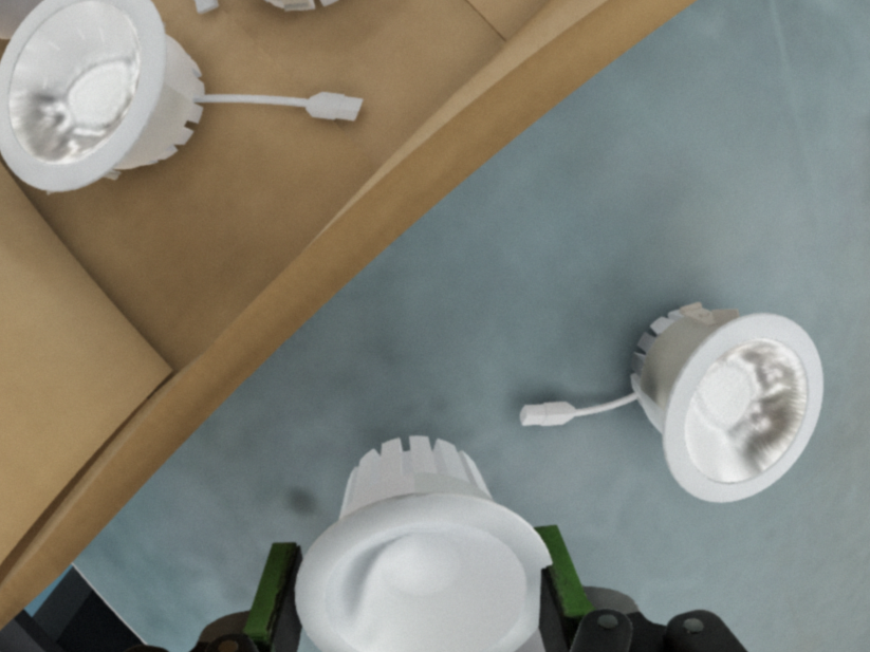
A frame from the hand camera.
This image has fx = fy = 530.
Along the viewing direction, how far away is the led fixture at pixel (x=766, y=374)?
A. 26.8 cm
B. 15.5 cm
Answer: B. 15.5 cm
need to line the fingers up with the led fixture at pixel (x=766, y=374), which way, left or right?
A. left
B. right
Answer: B. right
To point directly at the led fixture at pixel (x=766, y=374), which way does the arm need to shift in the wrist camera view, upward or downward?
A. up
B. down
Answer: A. up
